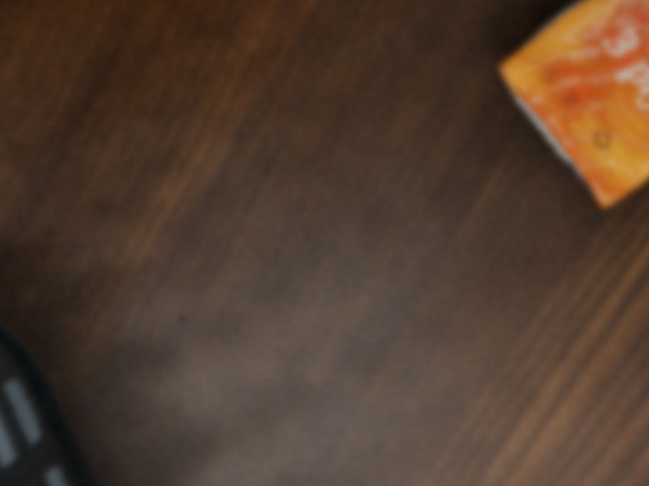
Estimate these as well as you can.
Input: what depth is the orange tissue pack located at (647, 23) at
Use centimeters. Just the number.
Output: 30.9
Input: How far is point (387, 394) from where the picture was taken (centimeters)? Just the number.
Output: 35.5
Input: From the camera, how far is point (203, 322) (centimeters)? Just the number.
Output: 36.1
